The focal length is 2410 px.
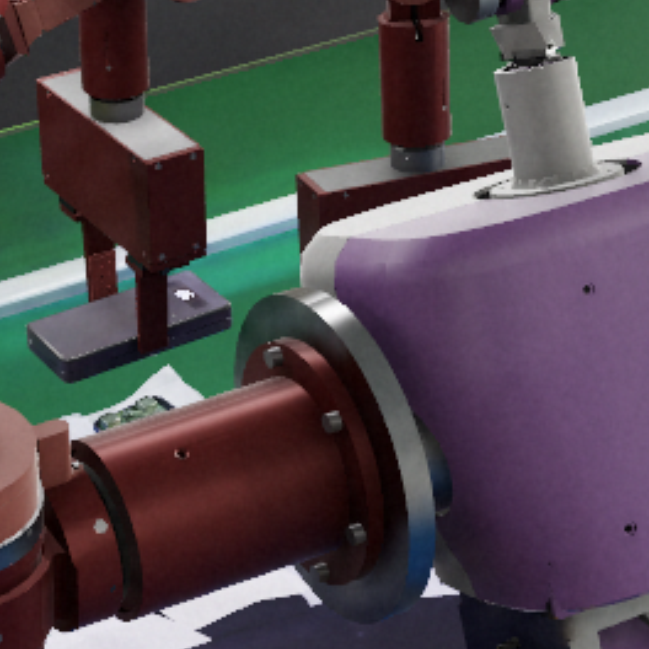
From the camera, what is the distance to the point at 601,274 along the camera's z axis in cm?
121.2

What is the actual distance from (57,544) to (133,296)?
62.0cm

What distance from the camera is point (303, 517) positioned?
3.901 feet

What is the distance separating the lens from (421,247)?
1.20 metres

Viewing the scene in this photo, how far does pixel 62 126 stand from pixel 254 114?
91.7cm

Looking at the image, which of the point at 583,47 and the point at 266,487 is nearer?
the point at 266,487

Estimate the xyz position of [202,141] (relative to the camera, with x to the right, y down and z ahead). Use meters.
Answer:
(-0.128, -0.193, 2.530)

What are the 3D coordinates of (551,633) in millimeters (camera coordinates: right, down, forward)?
(118, 160, 1269)

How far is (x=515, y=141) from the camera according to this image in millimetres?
1282

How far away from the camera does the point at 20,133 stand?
2547mm

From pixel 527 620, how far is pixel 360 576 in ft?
0.38

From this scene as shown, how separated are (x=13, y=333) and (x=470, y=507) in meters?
1.03

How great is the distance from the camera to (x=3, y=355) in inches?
84.99

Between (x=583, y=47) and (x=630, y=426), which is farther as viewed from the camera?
(x=583, y=47)

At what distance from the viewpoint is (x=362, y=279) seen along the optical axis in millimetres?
1215

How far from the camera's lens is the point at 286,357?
48.01 inches
